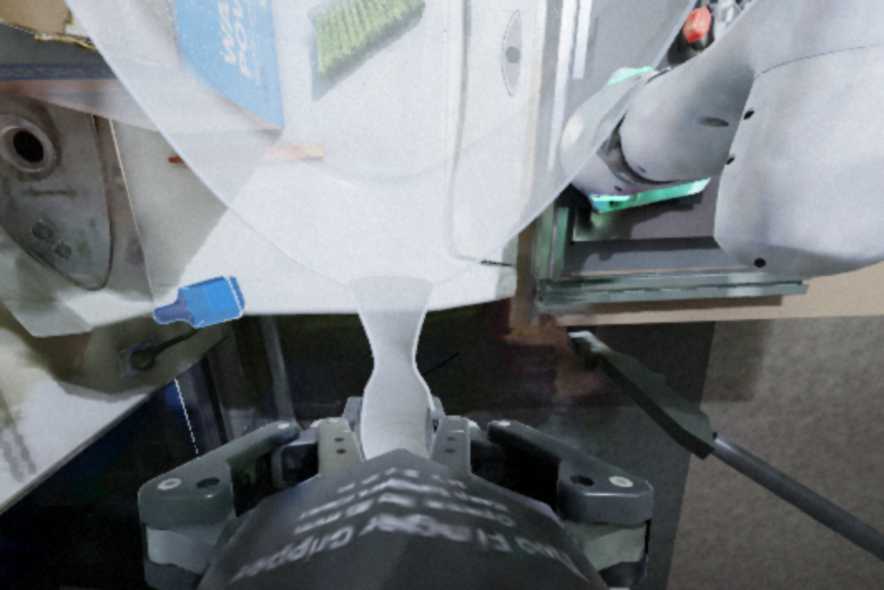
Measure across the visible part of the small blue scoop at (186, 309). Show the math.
True size ≈ 12.7 cm
Edges: (156, 319), (241, 292)
Size in pixels = √((241 − 156)² + (319 − 292)²) = 89 px
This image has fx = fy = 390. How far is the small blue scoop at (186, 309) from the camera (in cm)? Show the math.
Depth = focal length × true size / size in pixels = 390 × 12.7 / 89 = 55.7 cm
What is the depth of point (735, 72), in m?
0.302
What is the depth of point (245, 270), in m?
0.564
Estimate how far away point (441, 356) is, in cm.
161.5
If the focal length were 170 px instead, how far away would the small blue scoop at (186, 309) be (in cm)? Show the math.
Depth = focal length × true size / size in pixels = 170 × 12.7 / 89 = 24.3 cm
